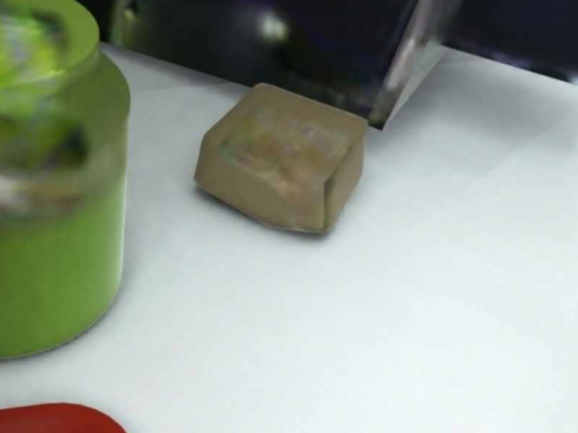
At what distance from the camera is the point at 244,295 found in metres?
0.327

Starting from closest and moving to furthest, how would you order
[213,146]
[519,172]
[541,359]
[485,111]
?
[541,359] → [213,146] → [519,172] → [485,111]

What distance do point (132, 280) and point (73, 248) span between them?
0.068 m

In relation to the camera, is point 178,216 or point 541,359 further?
point 178,216

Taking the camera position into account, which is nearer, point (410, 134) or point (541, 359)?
point (541, 359)

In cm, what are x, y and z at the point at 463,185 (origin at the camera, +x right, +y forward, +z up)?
(10.2, 42.4, 1.8)

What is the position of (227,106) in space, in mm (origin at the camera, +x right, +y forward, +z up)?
(-39, 453, 70)

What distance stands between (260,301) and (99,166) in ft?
0.361

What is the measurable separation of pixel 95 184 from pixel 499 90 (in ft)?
1.187

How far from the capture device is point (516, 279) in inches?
14.36

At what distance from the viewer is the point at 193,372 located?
0.288 meters

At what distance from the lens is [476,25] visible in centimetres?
42.5

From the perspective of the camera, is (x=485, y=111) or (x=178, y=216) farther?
(x=485, y=111)

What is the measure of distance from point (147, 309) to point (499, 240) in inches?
7.59

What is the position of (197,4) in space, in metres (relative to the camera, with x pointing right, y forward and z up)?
(-0.055, 0.430, 0.127)

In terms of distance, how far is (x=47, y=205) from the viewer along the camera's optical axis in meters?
0.236

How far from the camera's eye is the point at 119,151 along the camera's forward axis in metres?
0.258

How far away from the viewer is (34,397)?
0.878 feet

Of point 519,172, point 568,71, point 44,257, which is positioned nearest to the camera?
point 44,257

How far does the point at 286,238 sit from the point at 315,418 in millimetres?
107

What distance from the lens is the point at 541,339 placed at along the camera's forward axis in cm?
33.4

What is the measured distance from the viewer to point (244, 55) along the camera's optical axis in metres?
0.434

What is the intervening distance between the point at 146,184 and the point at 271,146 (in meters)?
0.074
